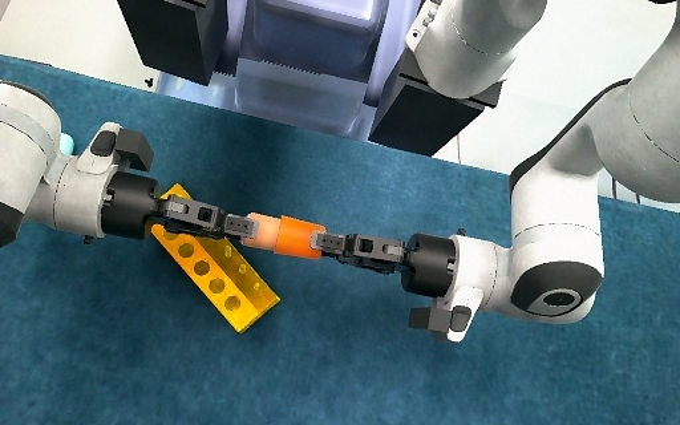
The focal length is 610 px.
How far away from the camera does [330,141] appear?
38.31 inches

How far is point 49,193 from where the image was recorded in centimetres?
66.1

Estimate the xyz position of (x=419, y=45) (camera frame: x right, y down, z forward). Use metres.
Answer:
(0.127, -0.268, 0.986)

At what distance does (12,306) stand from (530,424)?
787 millimetres

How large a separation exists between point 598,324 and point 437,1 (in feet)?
1.906

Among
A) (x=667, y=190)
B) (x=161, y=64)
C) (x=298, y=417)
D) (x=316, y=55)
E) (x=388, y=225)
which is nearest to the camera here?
(x=667, y=190)

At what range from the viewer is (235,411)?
2.903ft

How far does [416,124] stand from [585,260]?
1.909 ft

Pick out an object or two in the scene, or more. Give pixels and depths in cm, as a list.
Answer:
- orange cup (288, 231): 71.1 cm

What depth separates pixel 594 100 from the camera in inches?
23.07

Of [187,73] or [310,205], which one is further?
[187,73]

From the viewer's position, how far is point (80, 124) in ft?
3.021

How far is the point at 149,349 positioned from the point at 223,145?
12.71 inches

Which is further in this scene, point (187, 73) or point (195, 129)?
point (187, 73)

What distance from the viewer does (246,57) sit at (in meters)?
1.146

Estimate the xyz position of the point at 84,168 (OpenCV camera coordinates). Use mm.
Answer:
(-281, -49, 674)

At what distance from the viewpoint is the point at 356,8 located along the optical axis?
0.988m

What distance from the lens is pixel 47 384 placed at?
856 millimetres
